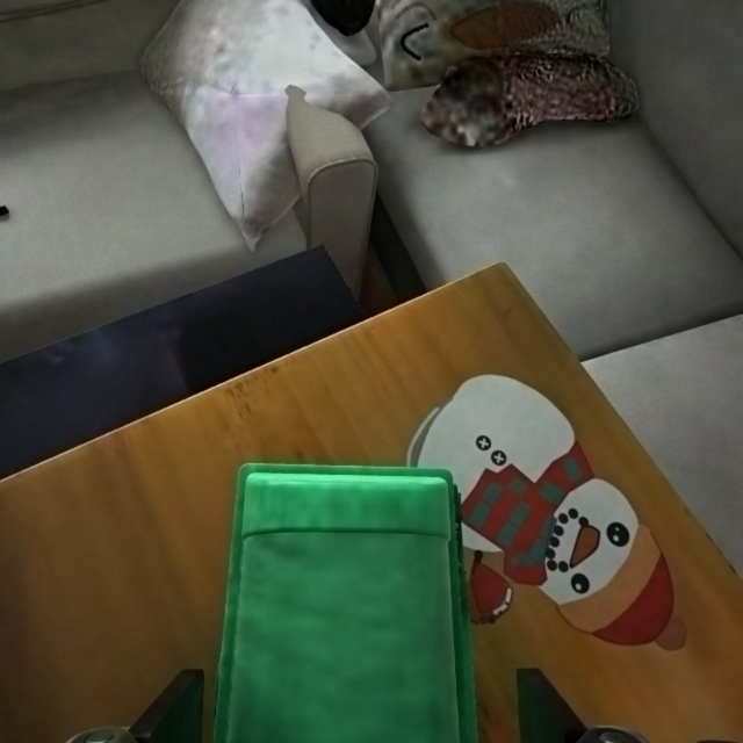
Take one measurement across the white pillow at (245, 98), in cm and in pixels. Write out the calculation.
True size ≈ 31.9 cm
Edges: (195, 147), (320, 28)
Apparent size = sqrt((320 - 195)^2 + (147 - 28)^2) = 173 px
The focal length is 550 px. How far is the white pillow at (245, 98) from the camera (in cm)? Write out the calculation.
Distance = focal length * true size / apparent size = 550 * 31.9 / 173 = 101.4 cm
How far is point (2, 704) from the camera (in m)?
0.216
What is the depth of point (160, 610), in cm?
23.5
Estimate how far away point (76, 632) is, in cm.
22.8
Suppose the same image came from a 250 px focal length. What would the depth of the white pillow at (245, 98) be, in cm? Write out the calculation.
Distance = focal length * true size / apparent size = 250 * 31.9 / 173 = 46.1 cm
